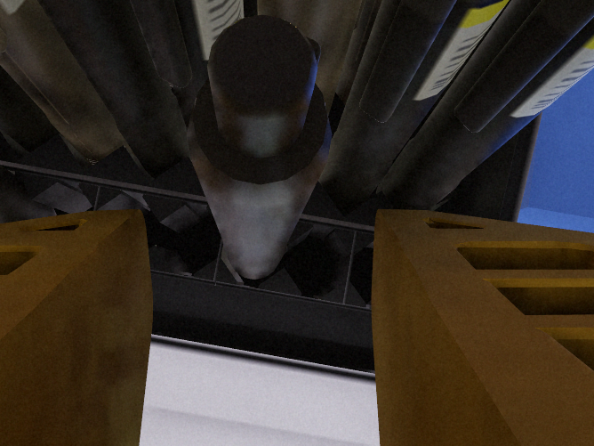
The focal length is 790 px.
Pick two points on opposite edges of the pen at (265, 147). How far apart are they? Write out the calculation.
Real span ≈ 1.0 cm
Edges: (188, 124), (324, 166)
Span in pixels = √((324 - 188)² + (166 - 124)²) = 142 px
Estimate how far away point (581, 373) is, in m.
0.034
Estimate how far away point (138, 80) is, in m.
0.107
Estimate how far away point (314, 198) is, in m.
0.149
